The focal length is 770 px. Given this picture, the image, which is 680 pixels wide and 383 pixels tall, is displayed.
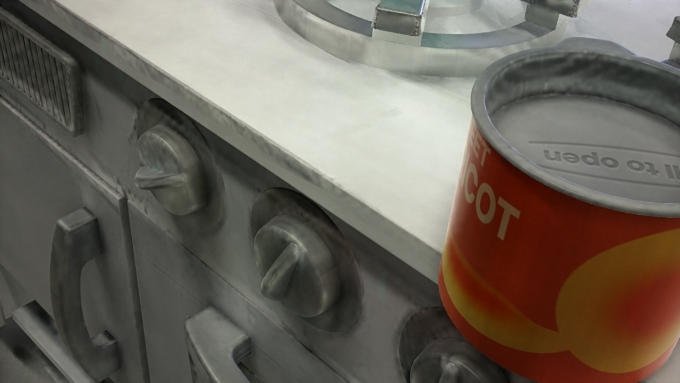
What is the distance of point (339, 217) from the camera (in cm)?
24.4

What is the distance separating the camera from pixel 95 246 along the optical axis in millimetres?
409

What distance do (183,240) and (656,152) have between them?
22.0cm

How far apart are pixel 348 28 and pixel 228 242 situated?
0.099m

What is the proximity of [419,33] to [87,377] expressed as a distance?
1.536 ft

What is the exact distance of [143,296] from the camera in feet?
1.327

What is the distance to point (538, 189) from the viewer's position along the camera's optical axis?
15.5cm

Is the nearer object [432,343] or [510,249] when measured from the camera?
[510,249]

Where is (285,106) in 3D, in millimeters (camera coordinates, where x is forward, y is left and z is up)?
(271, 19, 30)

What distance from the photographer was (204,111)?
274 mm

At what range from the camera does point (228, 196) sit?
0.299 m

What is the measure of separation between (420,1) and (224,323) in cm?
16.1

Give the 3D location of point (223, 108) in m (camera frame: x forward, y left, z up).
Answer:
(0.267, 0.040, 0.029)

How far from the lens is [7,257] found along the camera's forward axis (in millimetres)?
554

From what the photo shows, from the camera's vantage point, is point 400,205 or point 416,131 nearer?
point 400,205

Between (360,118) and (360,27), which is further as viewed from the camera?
(360,27)

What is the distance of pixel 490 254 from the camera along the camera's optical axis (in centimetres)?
17.3

